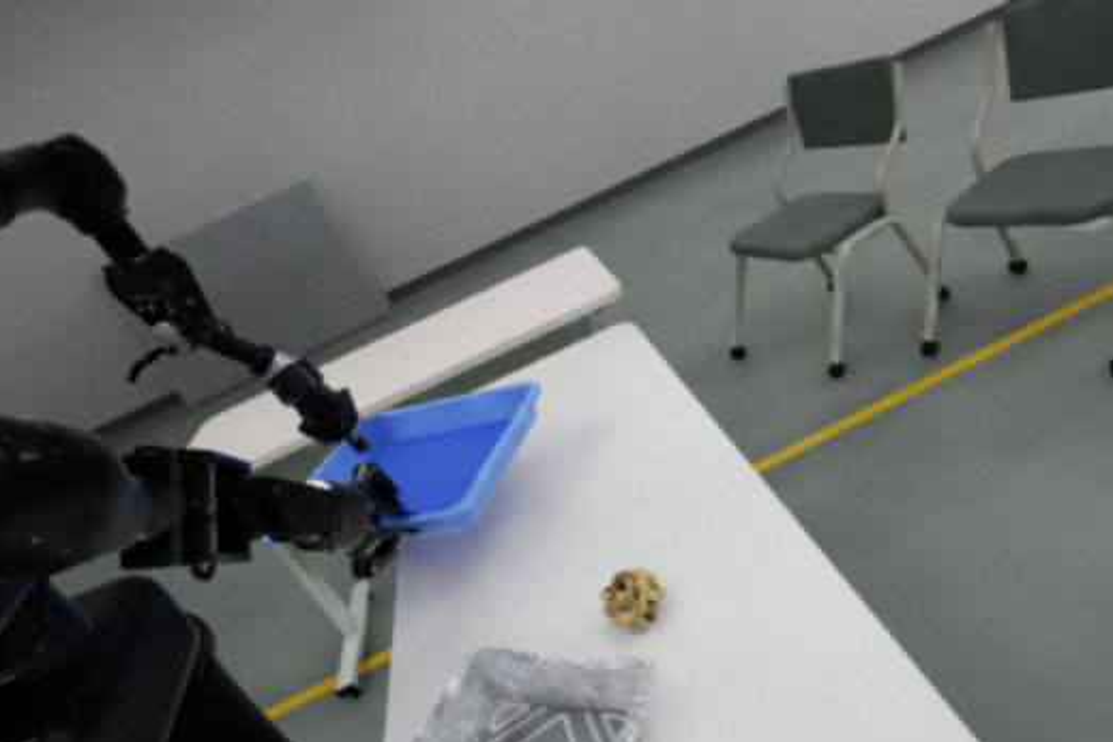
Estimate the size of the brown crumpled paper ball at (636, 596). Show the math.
True span: about 6.5 cm
Edges: (605, 604), (664, 589)
Span in the image = sqrt((664 - 605)^2 + (604 - 589)^2) = 61 px
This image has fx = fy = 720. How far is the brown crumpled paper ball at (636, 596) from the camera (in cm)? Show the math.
Distance = focal length * true span / span in the image = 720 * 6.5 / 61 = 76.7 cm
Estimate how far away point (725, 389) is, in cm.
267.1
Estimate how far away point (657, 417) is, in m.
1.106
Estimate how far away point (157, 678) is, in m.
0.722
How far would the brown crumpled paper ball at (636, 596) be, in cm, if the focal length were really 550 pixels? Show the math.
Distance = focal length * true span / span in the image = 550 * 6.5 / 61 = 58.6 cm
